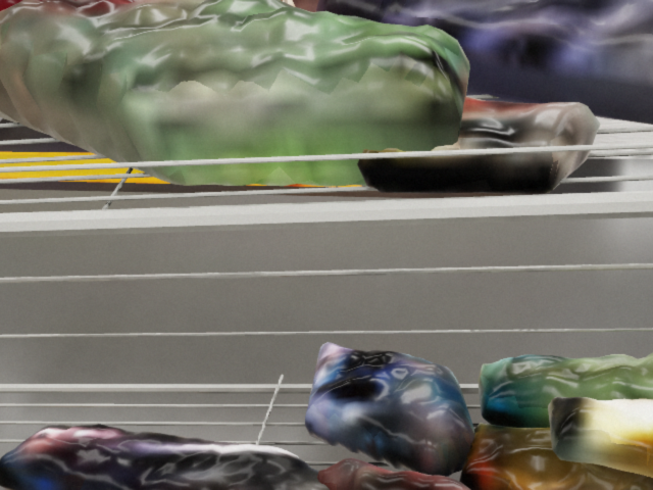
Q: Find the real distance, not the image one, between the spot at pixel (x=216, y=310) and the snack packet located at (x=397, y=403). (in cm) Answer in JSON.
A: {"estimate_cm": 100.1}
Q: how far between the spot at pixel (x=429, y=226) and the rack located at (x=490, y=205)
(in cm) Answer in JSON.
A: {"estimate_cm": 137.4}
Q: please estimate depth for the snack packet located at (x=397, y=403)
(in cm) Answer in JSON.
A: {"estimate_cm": 84.6}
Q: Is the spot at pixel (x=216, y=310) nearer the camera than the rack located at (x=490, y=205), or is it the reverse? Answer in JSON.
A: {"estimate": "rack located at (x=490, y=205)"}
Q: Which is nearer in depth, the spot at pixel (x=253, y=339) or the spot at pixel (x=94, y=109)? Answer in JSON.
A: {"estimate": "spot at pixel (x=94, y=109)"}
